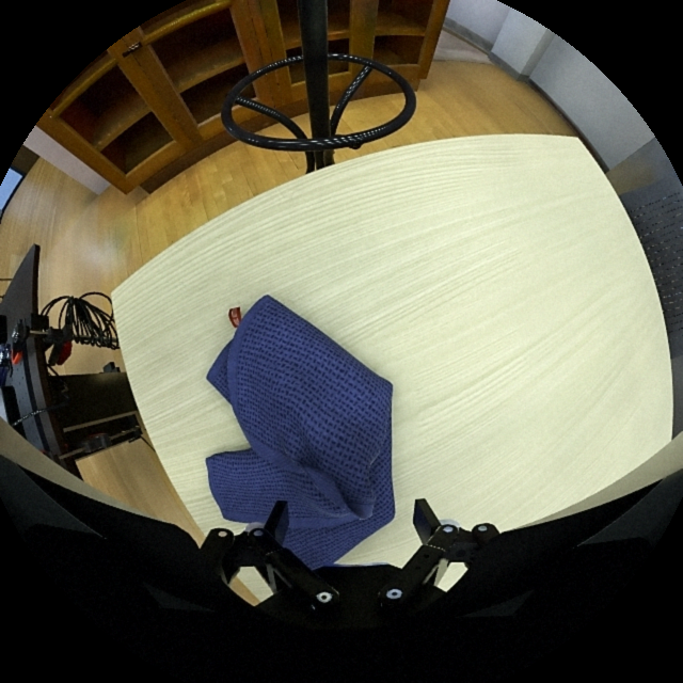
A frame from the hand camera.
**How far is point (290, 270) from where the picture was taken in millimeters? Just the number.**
237

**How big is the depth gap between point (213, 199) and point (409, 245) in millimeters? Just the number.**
738

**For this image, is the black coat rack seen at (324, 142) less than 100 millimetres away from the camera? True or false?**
False.

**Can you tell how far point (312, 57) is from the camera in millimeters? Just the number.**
203

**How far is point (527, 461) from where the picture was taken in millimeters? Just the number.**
222

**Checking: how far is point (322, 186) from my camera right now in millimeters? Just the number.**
243

